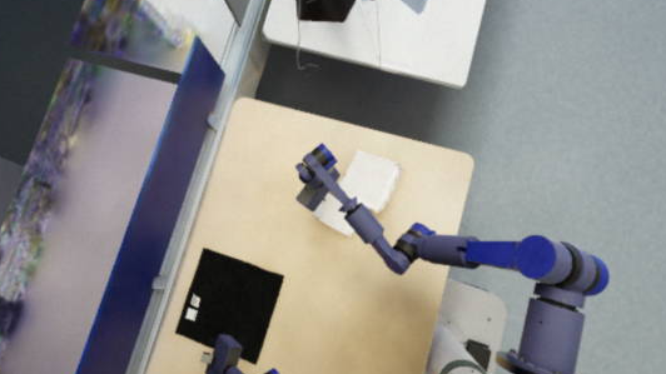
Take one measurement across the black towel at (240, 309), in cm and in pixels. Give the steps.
Physical size ≈ 31.0 cm
Opposite edges: (187, 291), (270, 319)
Apparent size = √((270 − 187)² + (319 − 291)²) = 88 px
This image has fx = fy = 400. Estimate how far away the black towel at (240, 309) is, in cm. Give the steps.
Depth = focal length × physical size / apparent size = 400 × 31.0 / 88 = 140.9 cm
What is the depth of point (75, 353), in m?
1.494
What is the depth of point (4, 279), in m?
1.581
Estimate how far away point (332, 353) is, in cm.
132.7
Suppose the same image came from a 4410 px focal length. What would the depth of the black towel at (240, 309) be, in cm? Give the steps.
Depth = focal length × physical size / apparent size = 4410 × 31.0 / 88 = 1553.5 cm
